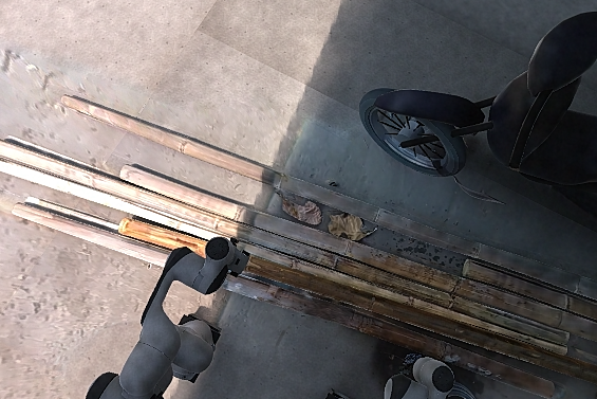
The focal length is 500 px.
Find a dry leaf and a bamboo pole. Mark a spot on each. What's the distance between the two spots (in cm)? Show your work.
Dry leaf: at (311, 215), depth ~ 227.9 cm
Bamboo pole: at (15, 149), depth ~ 219.5 cm
Difference in the image plane ~ 131.9 cm
Depth difference = 227.9 - 219.5 = 8.4 cm
Distance = sqrt(difference in the image plane**2 + depth difference**2) = sqrt(131.9**2 + 8.4**2) = 132.2 cm
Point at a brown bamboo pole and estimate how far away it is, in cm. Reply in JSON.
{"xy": [522, 350], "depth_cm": 213.0}
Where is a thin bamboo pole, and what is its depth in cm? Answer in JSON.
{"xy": [242, 245], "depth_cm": 218.8}
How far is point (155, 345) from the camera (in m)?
1.357
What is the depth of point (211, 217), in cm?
219.6
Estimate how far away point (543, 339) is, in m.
2.197
